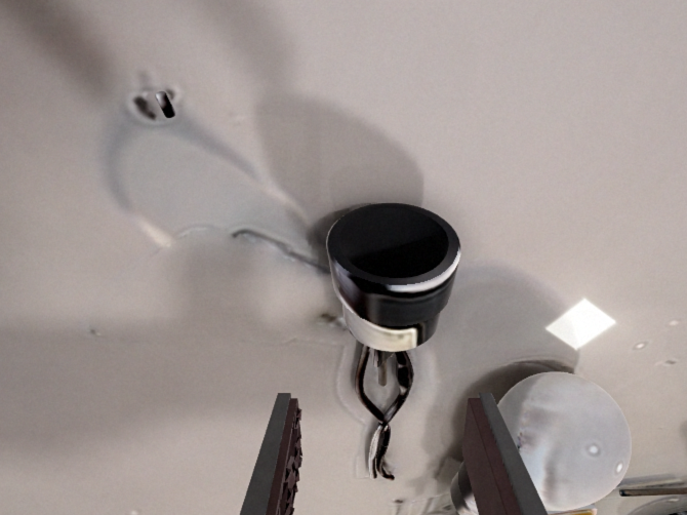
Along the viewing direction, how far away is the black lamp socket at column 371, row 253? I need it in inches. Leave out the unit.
6.8
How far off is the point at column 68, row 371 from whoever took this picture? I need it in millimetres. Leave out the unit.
220
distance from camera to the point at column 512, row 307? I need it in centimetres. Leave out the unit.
19.8
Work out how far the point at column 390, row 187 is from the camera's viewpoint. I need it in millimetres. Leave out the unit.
165
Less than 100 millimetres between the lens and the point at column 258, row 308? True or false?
False
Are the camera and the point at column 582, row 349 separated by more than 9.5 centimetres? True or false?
True
